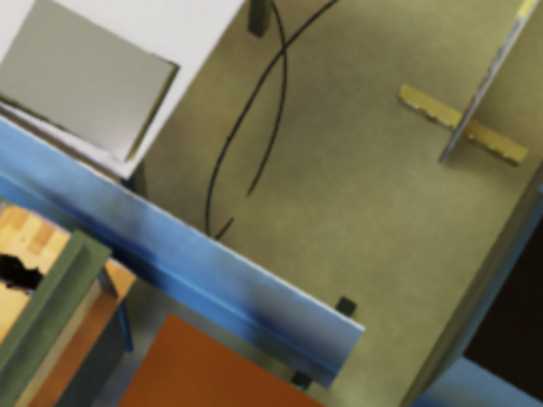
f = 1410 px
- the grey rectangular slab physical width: 0.2 m.
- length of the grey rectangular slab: 0.3 m.
